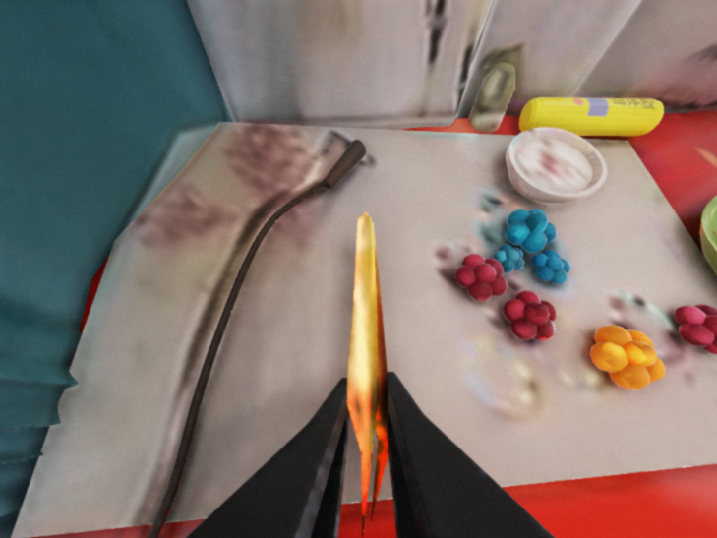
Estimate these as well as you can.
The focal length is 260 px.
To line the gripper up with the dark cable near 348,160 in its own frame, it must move 4 in up.
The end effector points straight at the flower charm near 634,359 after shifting 5 in right and 0 in up.
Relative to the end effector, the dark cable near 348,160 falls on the left.
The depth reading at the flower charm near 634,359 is 5 in.
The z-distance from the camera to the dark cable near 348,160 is 7 in.
